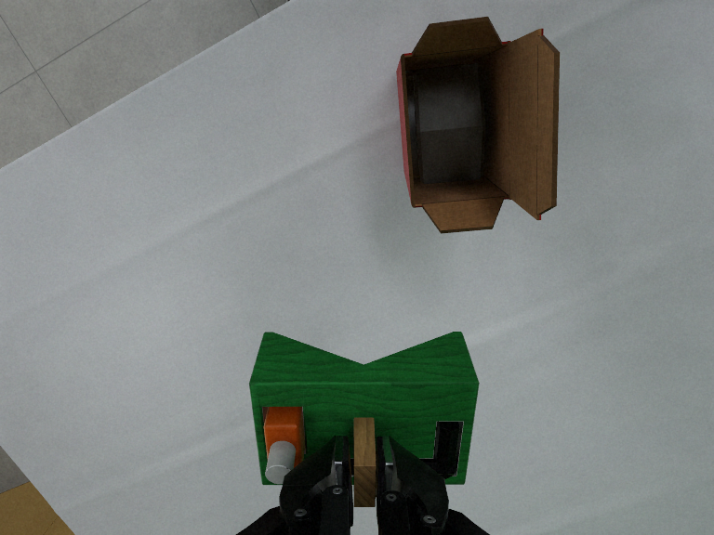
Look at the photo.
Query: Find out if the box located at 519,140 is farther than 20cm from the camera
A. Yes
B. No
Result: A
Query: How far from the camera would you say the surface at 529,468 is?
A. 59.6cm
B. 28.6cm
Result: A
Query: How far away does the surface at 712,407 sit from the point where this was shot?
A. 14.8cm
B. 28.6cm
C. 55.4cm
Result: C
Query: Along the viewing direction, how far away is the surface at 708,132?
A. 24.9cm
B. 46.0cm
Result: B
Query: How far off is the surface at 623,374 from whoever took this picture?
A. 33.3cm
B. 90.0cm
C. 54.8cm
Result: C
